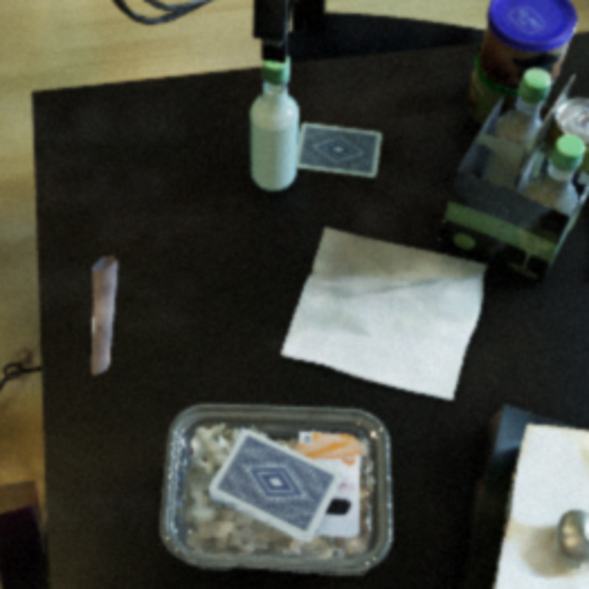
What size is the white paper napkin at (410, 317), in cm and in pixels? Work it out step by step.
Real span ~ 16.7 cm
Edges: (303, 291), (472, 333)
Span in the image = sqrt((472 - 303)**2 + (333 - 291)**2) = 174 px
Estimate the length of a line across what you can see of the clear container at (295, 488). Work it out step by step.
Real span ~ 17.2 cm
Edges: (173, 488), (384, 488)
Span in the image = 384 - 173 = 211 px
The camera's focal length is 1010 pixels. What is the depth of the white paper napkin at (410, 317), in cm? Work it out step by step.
Distance from the camera = focal length * real span / span in the image = 1010 * 16.7 / 174 = 96.9 cm
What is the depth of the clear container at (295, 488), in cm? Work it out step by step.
Distance from the camera = focal length * real span / span in the image = 1010 * 17.2 / 211 = 82.3 cm
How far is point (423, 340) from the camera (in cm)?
96.8
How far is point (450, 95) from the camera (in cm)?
112.8
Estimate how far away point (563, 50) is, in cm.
101.1
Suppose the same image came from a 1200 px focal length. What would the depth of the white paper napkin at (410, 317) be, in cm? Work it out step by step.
Distance from the camera = focal length * real span / span in the image = 1200 * 16.7 / 174 = 115.2 cm
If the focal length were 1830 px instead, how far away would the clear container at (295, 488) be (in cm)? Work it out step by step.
Distance from the camera = focal length * real span / span in the image = 1830 * 17.2 / 211 = 149.2 cm
